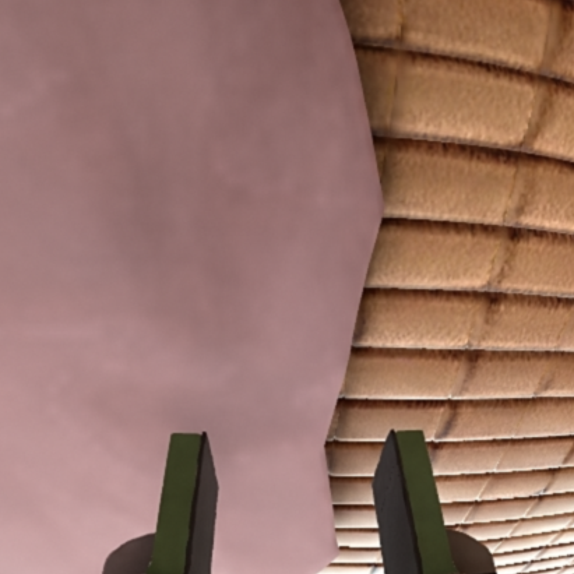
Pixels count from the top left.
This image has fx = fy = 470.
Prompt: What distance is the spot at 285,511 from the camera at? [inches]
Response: 6.3 in.

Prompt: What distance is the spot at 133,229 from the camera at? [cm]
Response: 10.5 cm.

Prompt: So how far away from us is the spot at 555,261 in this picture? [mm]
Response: 125 mm.

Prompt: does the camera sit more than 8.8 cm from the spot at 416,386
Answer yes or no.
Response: Yes.

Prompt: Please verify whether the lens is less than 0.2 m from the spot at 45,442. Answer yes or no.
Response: Yes.

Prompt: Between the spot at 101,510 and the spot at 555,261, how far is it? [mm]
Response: 200 mm.

